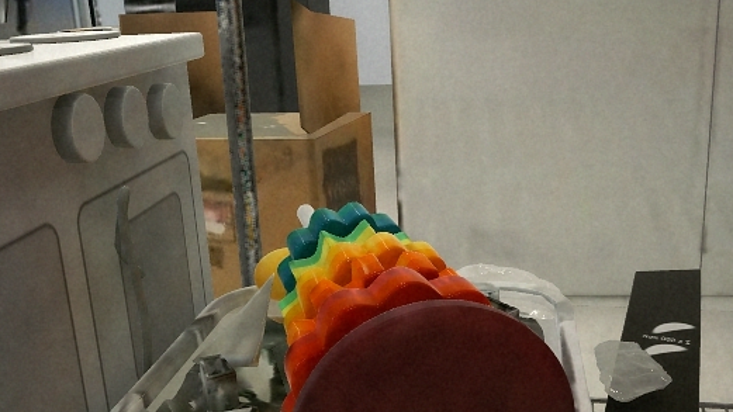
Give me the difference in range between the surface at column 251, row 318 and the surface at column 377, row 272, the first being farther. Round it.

14 centimetres

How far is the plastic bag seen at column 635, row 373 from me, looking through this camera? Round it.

53 centimetres

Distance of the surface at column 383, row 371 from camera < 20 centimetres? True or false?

false

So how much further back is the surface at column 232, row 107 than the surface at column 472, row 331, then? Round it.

36 centimetres

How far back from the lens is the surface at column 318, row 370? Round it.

41 centimetres

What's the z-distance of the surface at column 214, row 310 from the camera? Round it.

70 centimetres

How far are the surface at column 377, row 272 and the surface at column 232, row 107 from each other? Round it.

34 centimetres

